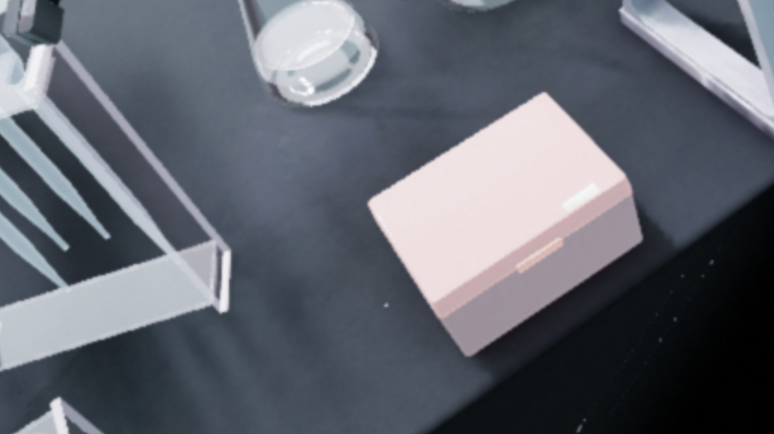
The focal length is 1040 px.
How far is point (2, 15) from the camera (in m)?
0.887
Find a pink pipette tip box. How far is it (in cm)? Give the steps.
Pixel: (484, 277)
Opposite edges: (415, 280), (605, 154)
Apparent size = √((605 - 415)² + (280 - 154)²) = 228 px
Physical size ≈ 11.4 cm
Depth = focal length × physical size / apparent size = 1040 × 11.4 / 228 = 52.0 cm
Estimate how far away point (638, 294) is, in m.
0.546
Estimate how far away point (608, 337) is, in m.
0.552
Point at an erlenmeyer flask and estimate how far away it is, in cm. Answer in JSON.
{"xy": [285, 2], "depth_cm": 65.4}
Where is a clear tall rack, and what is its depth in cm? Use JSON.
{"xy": [115, 141], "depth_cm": 52.5}
